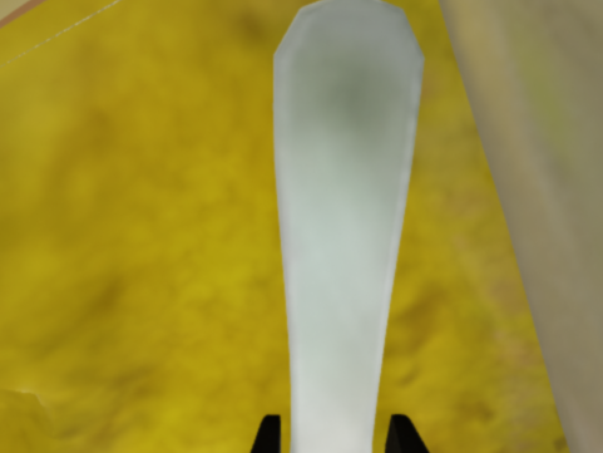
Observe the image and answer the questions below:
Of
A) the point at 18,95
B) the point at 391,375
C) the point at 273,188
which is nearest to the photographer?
the point at 18,95

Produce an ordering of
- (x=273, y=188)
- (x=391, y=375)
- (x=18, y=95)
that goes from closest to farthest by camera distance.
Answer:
(x=18, y=95), (x=273, y=188), (x=391, y=375)

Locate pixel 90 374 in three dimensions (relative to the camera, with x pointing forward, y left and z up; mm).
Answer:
(101, 37, -26)

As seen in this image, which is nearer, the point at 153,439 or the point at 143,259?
the point at 143,259

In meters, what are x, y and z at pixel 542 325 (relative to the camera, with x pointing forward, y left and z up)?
(0.102, -0.042, -0.017)

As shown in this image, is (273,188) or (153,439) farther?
(153,439)

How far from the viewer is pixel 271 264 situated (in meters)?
0.101

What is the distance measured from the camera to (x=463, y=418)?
0.126 m

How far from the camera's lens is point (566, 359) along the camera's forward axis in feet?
0.291

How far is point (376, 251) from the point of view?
0.083 m

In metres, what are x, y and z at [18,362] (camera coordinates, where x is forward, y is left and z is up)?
(0.087, 0.043, -0.020)

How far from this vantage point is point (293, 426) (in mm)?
103

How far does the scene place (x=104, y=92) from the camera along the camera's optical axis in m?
0.081

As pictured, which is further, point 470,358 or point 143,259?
point 470,358

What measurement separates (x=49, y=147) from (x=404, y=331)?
7.0 centimetres

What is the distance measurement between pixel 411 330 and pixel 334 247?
38 mm

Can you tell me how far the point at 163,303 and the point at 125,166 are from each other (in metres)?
0.027

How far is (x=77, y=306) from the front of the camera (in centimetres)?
8.8

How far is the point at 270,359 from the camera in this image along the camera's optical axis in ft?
0.377

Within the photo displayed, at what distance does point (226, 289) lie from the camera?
0.105 m

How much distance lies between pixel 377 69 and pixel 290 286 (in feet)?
0.108

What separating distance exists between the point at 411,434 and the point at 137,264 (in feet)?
0.195
